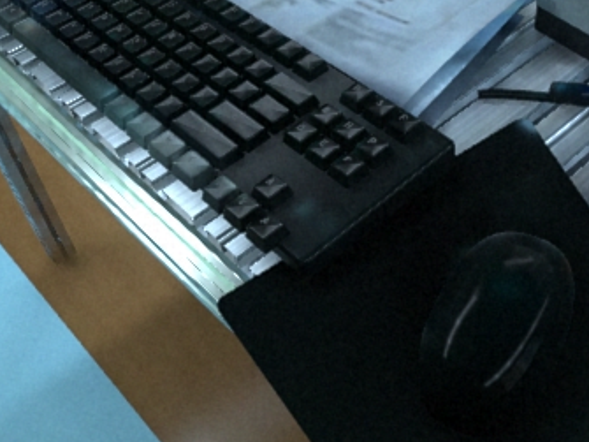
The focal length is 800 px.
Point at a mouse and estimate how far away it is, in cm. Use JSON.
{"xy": [472, 381], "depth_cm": 32.7}
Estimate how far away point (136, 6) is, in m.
0.540
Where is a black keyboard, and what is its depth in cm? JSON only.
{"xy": [153, 30], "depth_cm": 51.9}
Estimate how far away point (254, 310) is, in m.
0.391
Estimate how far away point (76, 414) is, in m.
1.179
